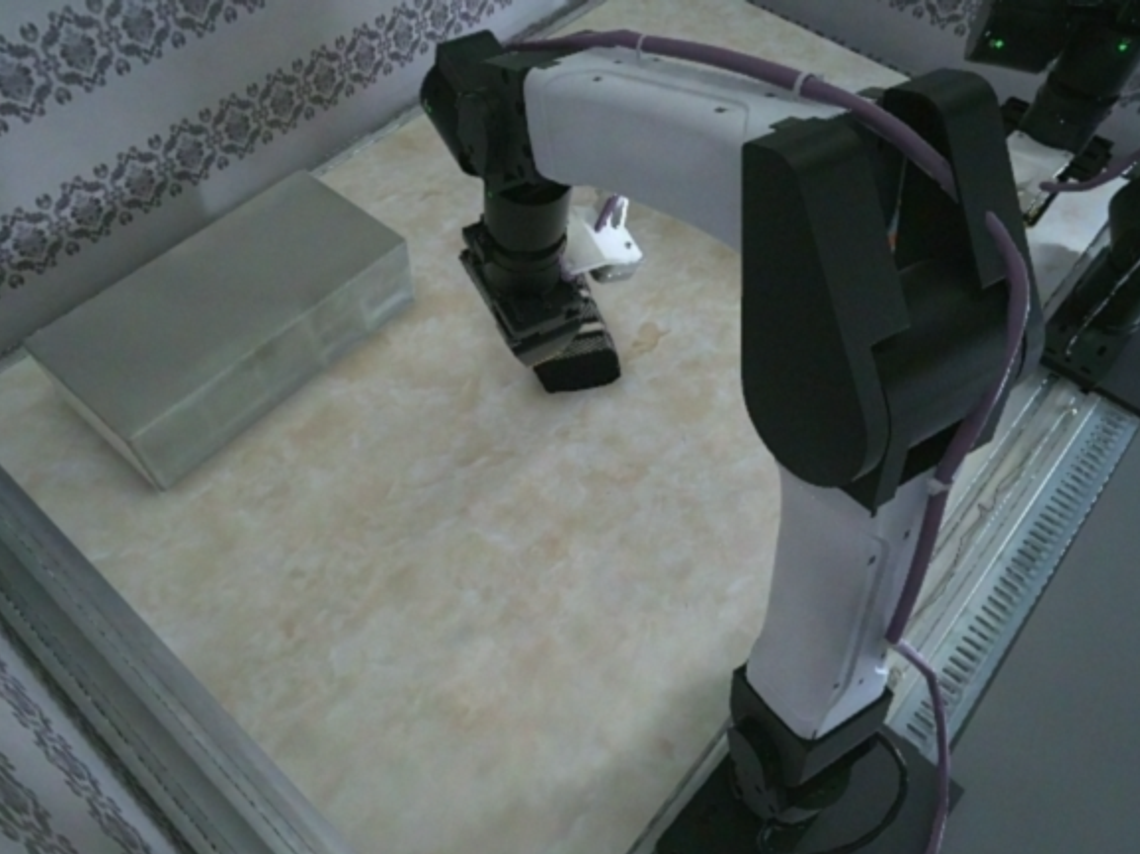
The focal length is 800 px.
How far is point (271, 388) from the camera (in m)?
0.722
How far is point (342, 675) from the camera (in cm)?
61.6
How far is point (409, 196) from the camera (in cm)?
90.0
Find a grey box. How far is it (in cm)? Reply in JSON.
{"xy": [261, 277], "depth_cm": 72.0}
